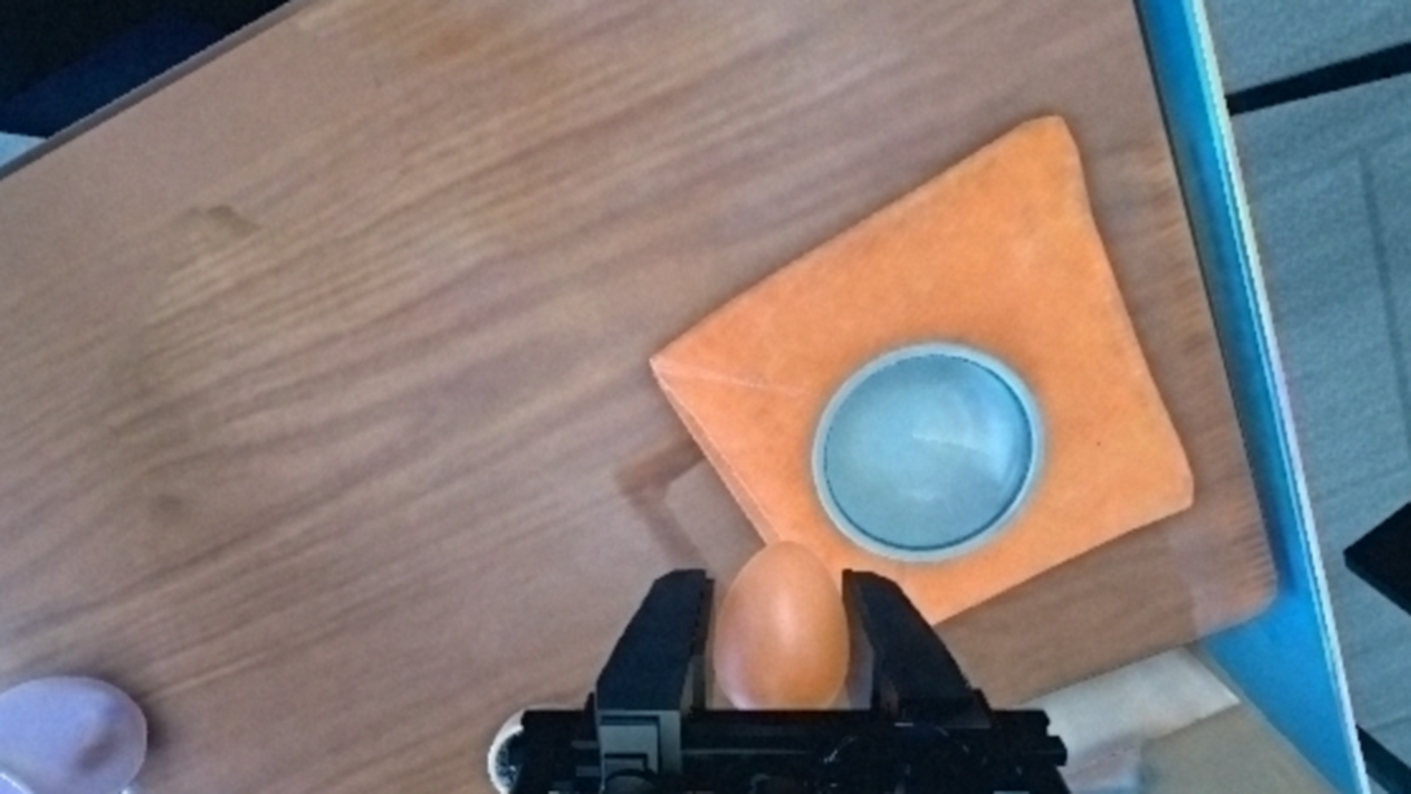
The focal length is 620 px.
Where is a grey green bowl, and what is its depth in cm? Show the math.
Position in the image: (944, 415)
Opposite edges: (814, 452), (1043, 452)
Span in the image = 1043 − 814 = 229 px
Real span ≈ 7.1 cm
Depth = focal length × real span / span in the image = 620 × 7.1 / 229 = 19.2 cm
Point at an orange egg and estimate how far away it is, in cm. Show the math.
Position in the image: (780, 605)
Opposite edges: (715, 624), (846, 624)
Span in the image = 846 − 715 = 131 px
Real span ≈ 2.9 cm
Depth = focal length × real span / span in the image = 620 × 2.9 / 131 = 13.7 cm
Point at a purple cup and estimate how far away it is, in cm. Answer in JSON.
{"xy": [1, 759], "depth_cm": 20.8}
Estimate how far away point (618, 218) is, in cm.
20.2
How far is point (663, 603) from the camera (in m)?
0.13
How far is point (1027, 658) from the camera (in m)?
0.25
